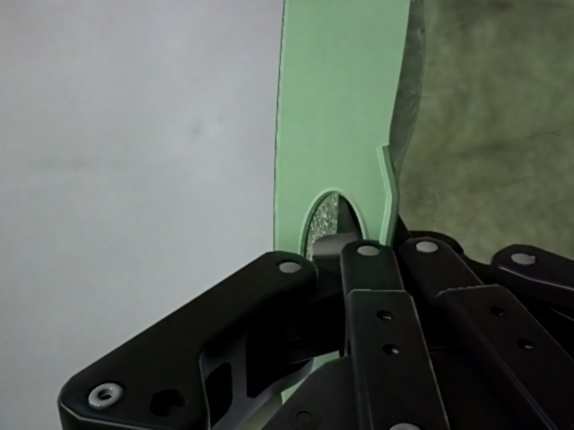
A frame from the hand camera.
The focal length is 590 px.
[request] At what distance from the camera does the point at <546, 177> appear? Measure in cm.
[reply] 34.5
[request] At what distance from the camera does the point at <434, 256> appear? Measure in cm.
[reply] 12.6
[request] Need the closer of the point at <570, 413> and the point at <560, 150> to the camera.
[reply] point at <570, 413>
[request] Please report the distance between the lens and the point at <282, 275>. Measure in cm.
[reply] 12.0
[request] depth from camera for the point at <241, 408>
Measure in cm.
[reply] 11.7
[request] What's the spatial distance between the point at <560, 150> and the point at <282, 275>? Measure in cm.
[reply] 28.6
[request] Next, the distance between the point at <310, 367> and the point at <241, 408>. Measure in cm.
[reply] 2.1
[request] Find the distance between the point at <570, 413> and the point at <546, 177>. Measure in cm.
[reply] 29.1
